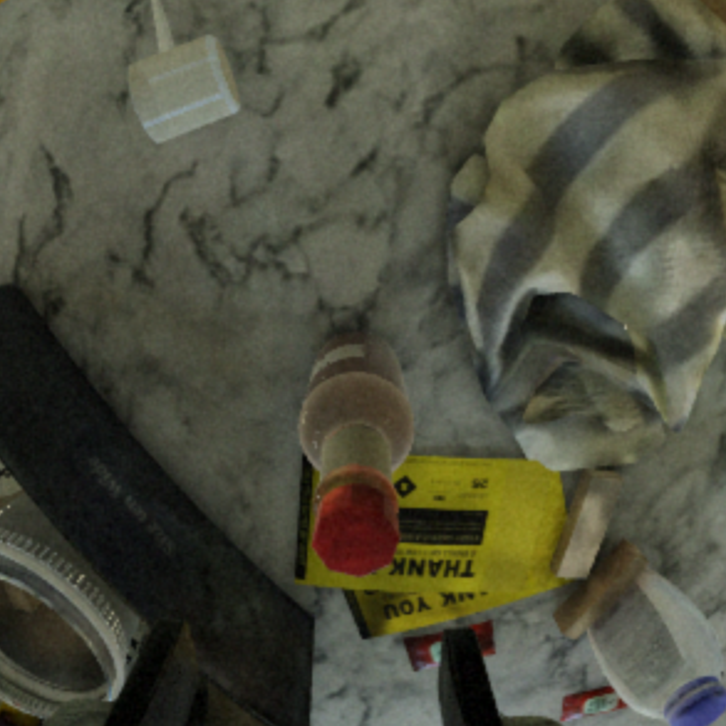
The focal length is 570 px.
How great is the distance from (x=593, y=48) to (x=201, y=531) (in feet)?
1.17

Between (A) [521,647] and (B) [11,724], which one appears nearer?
(B) [11,724]

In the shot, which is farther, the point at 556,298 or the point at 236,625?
the point at 236,625

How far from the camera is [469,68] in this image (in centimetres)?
28.2

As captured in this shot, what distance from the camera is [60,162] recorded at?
0.962ft

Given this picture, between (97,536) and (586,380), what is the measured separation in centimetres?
25.3

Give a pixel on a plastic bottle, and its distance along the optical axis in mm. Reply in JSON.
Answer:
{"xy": [647, 625], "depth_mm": 305}

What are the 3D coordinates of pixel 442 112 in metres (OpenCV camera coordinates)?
(0.045, -0.137, 0.289)

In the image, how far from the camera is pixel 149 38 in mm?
275

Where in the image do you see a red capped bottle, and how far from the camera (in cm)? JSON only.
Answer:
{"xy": [350, 382], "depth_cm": 22.6}

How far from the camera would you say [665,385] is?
213mm

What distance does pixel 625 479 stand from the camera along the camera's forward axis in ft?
1.14

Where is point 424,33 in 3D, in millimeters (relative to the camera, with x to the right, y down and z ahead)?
(36, -182, 277)

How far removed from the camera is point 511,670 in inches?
15.35

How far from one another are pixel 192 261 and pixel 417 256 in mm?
128

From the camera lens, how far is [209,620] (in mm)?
277

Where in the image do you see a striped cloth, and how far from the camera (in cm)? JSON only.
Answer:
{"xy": [576, 187], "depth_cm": 23.8}

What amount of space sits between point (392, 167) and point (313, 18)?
98 mm

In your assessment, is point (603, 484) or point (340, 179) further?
point (603, 484)

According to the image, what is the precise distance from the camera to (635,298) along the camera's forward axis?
0.22 metres
